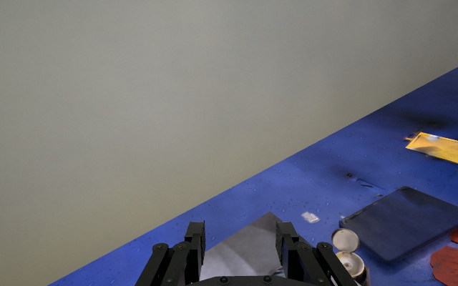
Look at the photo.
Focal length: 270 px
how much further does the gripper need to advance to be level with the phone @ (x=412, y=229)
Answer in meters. 0.260 m
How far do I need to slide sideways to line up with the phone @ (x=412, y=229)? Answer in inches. 11.5 in right
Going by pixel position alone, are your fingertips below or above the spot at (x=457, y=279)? Above
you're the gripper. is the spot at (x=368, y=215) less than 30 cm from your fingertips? No
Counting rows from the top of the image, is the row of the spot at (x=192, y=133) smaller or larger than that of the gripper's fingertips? Smaller
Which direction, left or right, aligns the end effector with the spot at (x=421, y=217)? Right
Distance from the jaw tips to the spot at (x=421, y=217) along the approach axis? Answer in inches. 11.0 in
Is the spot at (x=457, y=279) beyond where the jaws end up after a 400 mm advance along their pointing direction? No
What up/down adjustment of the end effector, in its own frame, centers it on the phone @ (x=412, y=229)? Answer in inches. 5.6 in down
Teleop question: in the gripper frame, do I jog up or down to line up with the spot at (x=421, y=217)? Down
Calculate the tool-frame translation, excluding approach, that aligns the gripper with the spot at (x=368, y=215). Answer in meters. 0.243 m right and 0.140 m down
